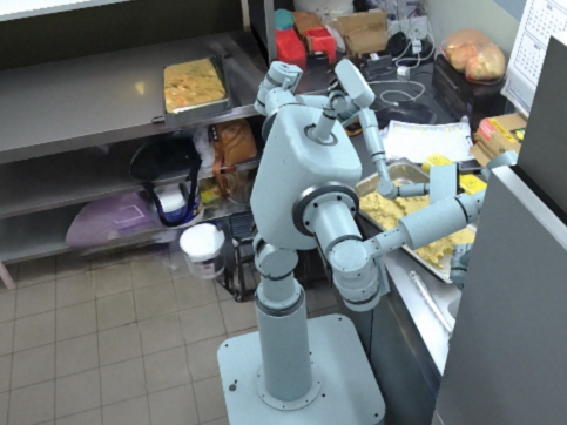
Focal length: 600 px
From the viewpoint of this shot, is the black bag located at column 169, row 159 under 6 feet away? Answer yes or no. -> no
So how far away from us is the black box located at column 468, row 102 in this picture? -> Its depth is about 7.8 feet.
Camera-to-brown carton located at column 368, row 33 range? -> 9.7 feet from the camera.
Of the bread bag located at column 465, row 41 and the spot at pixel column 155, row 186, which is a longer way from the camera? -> The spot at pixel column 155, row 186 is the farther one.
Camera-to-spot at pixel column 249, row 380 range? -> About 7.4 feet.
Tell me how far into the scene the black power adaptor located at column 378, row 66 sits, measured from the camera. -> Depth: 9.2 feet.
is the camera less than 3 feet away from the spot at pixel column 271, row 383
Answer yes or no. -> no
